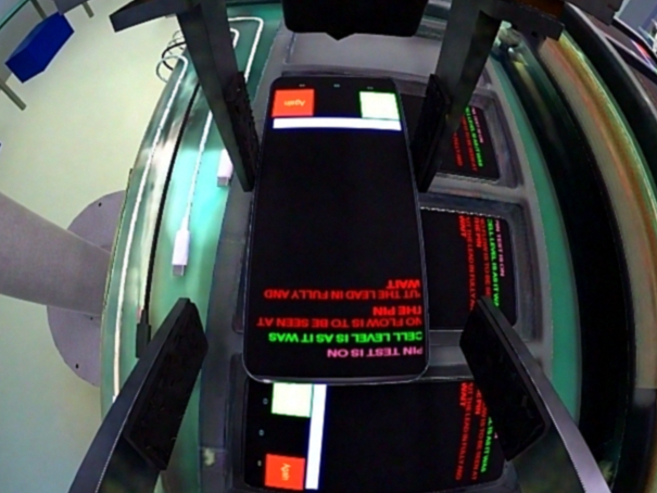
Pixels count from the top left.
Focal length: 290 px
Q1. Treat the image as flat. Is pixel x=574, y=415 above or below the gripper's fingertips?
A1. In the image, pixel x=574, y=415 is below the gripper's fingertips.

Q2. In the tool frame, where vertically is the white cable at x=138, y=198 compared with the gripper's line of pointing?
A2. Nudge it 1.4 cm up.

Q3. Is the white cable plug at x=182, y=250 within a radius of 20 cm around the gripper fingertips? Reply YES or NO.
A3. YES

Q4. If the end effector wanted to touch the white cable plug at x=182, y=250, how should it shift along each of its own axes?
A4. In the end effector's own frame, reaching the white cable plug at x=182, y=250 takes a move of 9.3 cm to the left, 1.3 cm down and 7.9 cm forward.

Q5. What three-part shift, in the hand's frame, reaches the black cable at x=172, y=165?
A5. Should be 11.8 cm to the left, 3.2 cm up and 12.8 cm forward.

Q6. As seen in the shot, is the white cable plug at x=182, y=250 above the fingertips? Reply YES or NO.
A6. YES.

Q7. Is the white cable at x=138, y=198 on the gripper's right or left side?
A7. I'm going with left.

